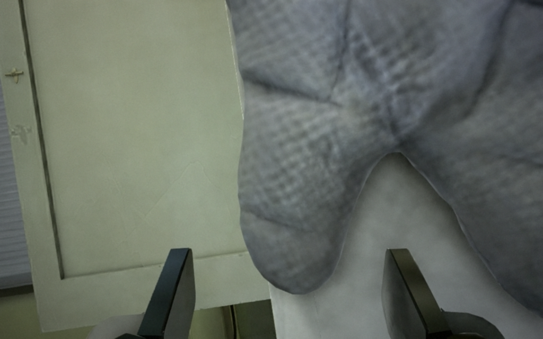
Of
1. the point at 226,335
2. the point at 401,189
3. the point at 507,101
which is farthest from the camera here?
the point at 226,335

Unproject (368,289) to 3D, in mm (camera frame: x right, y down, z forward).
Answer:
(43, 53, 190)

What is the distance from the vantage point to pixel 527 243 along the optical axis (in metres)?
0.15

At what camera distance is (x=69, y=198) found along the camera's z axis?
2.052 feet

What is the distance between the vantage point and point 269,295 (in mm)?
614

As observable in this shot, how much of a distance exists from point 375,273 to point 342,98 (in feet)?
0.28

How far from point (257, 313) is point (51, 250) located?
0.65m

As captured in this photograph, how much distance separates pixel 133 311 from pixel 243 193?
0.53m

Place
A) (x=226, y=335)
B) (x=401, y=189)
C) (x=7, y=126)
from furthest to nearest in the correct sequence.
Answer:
(x=7, y=126) → (x=226, y=335) → (x=401, y=189)

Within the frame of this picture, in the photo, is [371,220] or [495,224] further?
[371,220]

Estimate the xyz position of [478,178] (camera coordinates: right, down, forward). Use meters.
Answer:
(0.070, 0.003, 0.145)

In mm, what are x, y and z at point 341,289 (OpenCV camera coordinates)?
(31, 54, 191)

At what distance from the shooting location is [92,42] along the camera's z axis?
62.6 cm

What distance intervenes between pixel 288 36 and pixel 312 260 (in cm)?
8.2

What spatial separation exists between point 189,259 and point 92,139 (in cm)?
55.4

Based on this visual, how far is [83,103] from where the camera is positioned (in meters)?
0.63

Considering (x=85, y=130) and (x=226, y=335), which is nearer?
(x=85, y=130)

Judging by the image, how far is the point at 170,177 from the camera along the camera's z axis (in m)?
0.62

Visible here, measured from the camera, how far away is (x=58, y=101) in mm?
626

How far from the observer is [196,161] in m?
0.62

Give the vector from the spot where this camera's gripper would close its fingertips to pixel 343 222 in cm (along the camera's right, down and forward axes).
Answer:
(2.1, -1.1, 1.8)

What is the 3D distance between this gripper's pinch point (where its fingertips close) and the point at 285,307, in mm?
61

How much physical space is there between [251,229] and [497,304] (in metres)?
0.11

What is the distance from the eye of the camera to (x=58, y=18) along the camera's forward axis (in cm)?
62.6

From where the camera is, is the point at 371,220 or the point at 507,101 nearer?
the point at 507,101

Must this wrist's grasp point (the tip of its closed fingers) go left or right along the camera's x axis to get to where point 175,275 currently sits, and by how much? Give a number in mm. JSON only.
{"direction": "left", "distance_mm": 32}

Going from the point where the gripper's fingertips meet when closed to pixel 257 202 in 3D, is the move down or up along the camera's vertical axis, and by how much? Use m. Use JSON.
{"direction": "up", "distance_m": 0.019}
